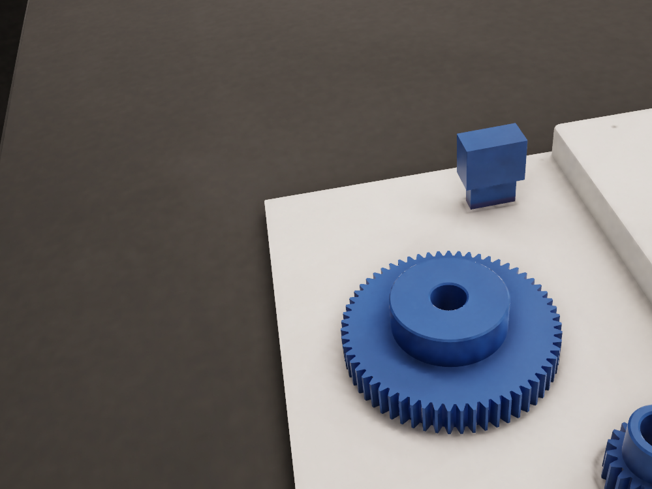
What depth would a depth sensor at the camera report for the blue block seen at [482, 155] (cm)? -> 25.1
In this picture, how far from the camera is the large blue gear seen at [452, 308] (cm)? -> 21.7
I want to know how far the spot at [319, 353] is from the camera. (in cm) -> 22.4
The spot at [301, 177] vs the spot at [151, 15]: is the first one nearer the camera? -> Yes.
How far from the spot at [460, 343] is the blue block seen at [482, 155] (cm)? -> 8.1
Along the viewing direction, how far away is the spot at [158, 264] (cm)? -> 27.4
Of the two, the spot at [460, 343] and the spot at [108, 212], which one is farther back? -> spot at [108, 212]
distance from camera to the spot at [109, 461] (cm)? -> 21.0
